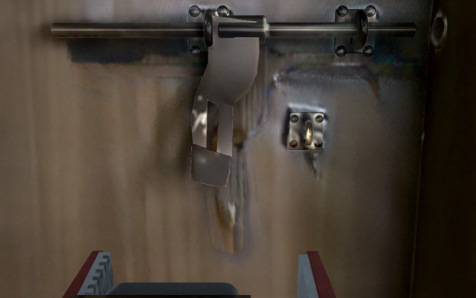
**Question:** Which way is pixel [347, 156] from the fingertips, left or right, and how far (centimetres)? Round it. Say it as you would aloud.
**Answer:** Eight centimetres to the right

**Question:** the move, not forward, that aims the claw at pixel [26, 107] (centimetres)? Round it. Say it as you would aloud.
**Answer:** Twelve centimetres to the left and three centimetres up

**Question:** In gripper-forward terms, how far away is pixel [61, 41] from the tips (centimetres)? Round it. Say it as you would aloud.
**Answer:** Thirteen centimetres

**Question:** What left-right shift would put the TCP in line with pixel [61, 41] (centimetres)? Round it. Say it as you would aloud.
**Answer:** Nine centimetres to the left

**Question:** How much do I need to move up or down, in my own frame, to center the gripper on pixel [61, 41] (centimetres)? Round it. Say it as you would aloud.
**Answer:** Seven centimetres up

